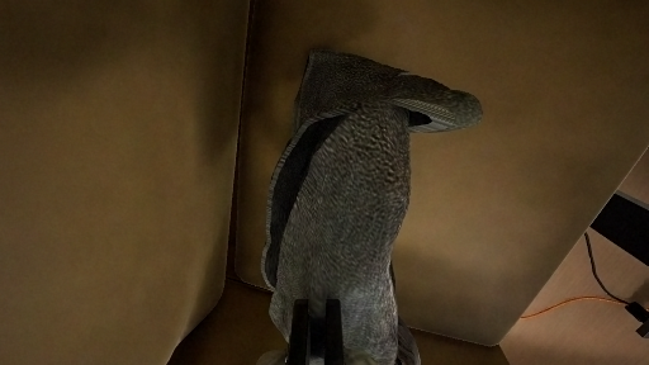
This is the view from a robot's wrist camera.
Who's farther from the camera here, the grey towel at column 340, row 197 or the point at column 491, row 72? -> Comparing the grey towel at column 340, row 197 with the point at column 491, row 72, the object at greater depth is the point at column 491, row 72.
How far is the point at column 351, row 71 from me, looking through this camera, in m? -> The point at column 351, row 71 appears at a camera distance of 0.277 meters.
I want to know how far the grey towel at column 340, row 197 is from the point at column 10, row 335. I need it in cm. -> A straight line from the grey towel at column 340, row 197 to the point at column 10, row 335 would be 18.0 centimeters long.
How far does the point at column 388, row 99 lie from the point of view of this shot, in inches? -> From where the picture was taken, the point at column 388, row 99 is about 6.7 inches away.
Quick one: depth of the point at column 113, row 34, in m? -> The distance between the lens and the point at column 113, row 34 is 0.133 meters.
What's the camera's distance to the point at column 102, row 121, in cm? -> The distance between the lens and the point at column 102, row 121 is 14.0 centimeters.
